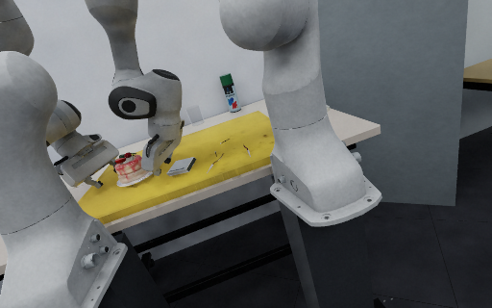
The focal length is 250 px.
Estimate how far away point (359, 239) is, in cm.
54.9
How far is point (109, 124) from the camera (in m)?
1.306
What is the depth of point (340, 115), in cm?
87.3
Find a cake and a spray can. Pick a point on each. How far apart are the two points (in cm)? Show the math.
Cake: pixel (128, 164), depth ≈ 75.8 cm
Spray can: pixel (233, 104), depth ≈ 133.2 cm
Offset in the image plane ≈ 41.4 cm
Depth offset = 133.2 - 75.8 = 57.4 cm
Straight-line distance = √(offset in the image plane² + depth offset²) = √(41.4² + 57.4²) = 70.8 cm
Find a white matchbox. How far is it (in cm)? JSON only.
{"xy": [185, 166], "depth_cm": 76.5}
